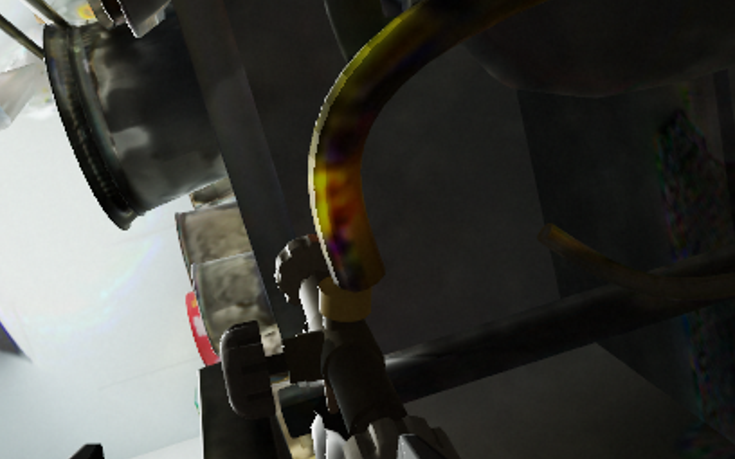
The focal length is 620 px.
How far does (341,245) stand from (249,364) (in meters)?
0.043

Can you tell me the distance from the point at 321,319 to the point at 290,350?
0.016 meters

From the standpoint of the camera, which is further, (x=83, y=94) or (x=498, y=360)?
(x=83, y=94)

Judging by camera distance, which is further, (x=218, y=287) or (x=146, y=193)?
(x=218, y=287)

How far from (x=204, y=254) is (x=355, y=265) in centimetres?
83.2

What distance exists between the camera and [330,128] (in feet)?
0.556

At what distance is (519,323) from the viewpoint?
0.483 m

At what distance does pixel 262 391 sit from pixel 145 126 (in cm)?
53.1

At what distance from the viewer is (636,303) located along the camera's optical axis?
0.486 metres

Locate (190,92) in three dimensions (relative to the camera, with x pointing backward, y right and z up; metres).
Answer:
(-0.652, -0.193, 0.150)

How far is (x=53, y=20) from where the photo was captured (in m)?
0.649

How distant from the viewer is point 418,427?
14.8 centimetres

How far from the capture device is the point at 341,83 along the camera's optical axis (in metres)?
0.168

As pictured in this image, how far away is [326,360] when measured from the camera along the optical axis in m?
0.186

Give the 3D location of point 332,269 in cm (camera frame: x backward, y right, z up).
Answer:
(-18.9, -1.1, -1.2)

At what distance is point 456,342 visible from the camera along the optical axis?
18.72 inches

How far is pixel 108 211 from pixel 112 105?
0.412 feet

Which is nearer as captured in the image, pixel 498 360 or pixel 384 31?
pixel 384 31

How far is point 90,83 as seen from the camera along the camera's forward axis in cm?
61.9

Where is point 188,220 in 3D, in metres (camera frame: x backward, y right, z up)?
(-1.006, -0.298, 0.015)

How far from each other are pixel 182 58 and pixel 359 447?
0.591m

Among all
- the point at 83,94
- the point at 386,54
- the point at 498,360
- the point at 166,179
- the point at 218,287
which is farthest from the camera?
the point at 218,287

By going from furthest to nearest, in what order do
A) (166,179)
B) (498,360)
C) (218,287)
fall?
(218,287), (166,179), (498,360)
